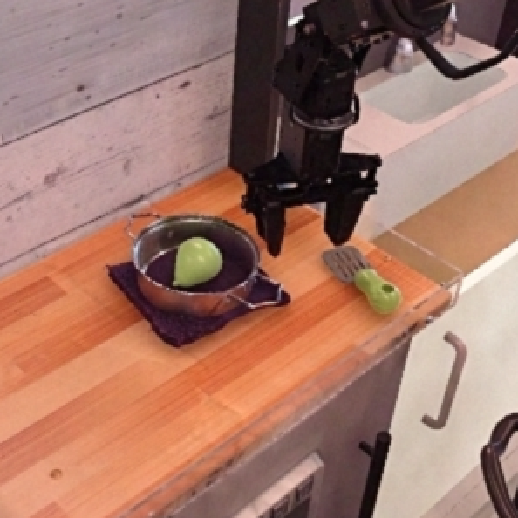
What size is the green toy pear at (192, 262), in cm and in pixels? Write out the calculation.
True size ≈ 3.4 cm
Endpoints: (176, 260), (221, 266)
Size in pixels = √((221 − 176)² + (266 − 260)²) = 45 px
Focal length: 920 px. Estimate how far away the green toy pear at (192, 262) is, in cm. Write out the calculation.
Depth = focal length × true size / size in pixels = 920 × 3.4 / 45 = 69.5 cm
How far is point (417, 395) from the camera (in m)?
0.896
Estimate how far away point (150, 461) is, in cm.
59.4
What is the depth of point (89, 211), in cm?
75.9
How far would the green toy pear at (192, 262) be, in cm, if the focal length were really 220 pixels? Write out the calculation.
Depth = focal length × true size / size in pixels = 220 × 3.4 / 45 = 16.6 cm
